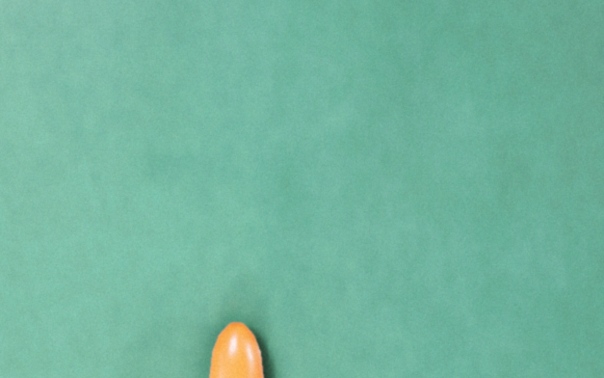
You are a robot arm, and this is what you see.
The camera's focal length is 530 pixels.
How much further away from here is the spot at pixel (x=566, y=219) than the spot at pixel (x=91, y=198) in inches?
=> 0.8 in farther.
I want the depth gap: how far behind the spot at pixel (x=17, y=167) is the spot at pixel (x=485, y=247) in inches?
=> That's about 0.9 in.
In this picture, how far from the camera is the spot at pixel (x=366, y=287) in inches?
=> Estimated at 5.6 in.
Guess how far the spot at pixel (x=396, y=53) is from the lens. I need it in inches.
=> The camera is 5.2 in from the spot at pixel (x=396, y=53).
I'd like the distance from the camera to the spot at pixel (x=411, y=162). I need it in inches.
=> Close to 5.4 in.
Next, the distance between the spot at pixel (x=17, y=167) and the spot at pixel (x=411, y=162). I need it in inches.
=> It comes to 3.8 in.
